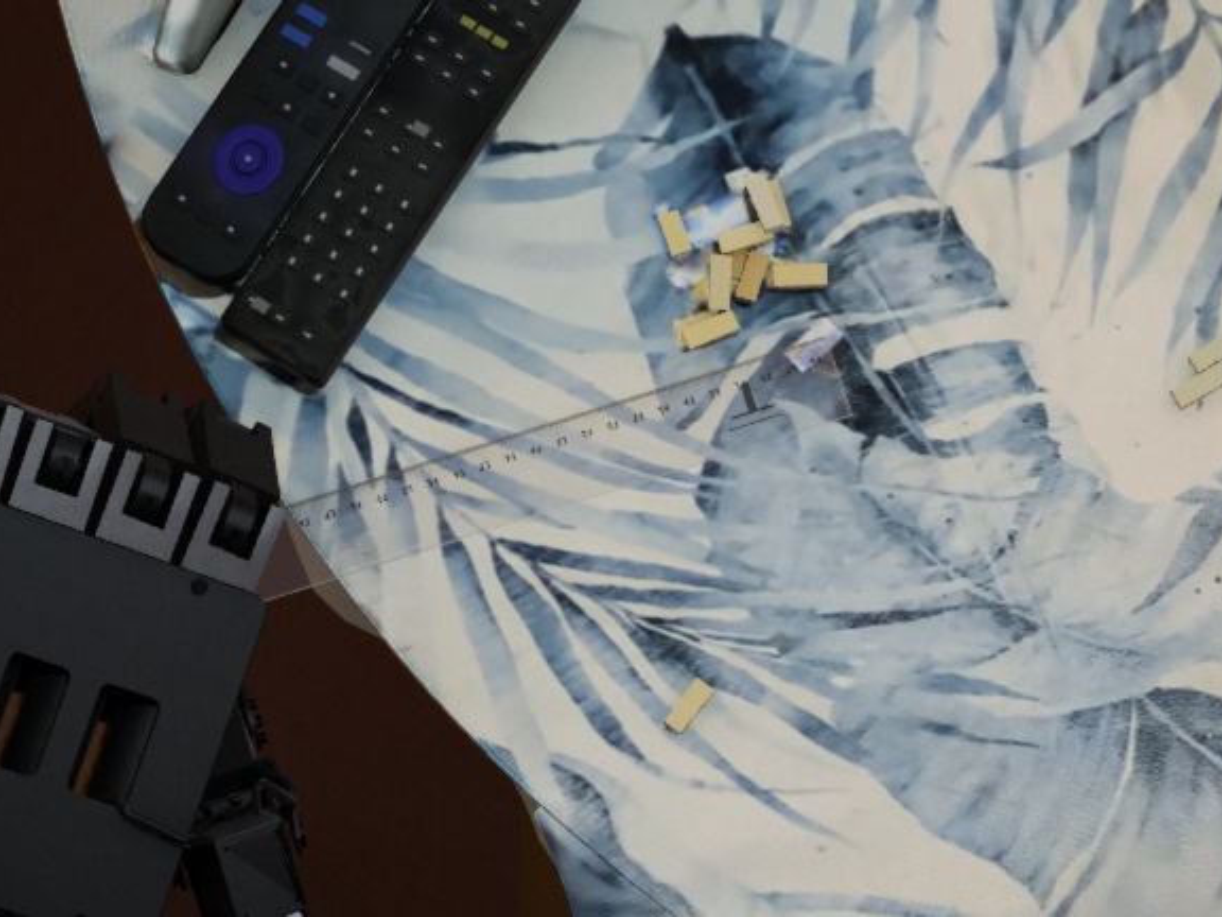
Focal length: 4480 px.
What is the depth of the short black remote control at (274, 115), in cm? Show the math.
True size ≈ 4.3 cm
Opposite edges: (226, 82), (329, 152)
Apparent size = sqrt((329 - 226)^2 + (152 - 82)^2) = 125 px
Distance from the camera = focal length * true size / apparent size = 4480 * 4.3 / 125 = 154.1 cm
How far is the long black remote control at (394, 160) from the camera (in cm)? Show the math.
True size ≈ 4.2 cm
Opposite edges: (347, 129), (449, 197)
Apparent size = sqrt((449 - 347)^2 + (197 - 129)^2) = 123 px
Distance from the camera = focal length * true size / apparent size = 4480 * 4.2 / 123 = 153.0 cm
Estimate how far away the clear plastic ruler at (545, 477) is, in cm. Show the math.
True size ≈ 2.9 cm
Opposite edges: (530, 429), (555, 509)
Apparent size = sqrt((555 - 530)^2 + (509 - 429)^2) = 84 px
Distance from the camera = focal length * true size / apparent size = 4480 * 2.9 / 84 = 154.7 cm
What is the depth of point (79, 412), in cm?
146.9
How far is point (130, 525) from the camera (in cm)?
138.5
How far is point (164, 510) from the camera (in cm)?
139.8
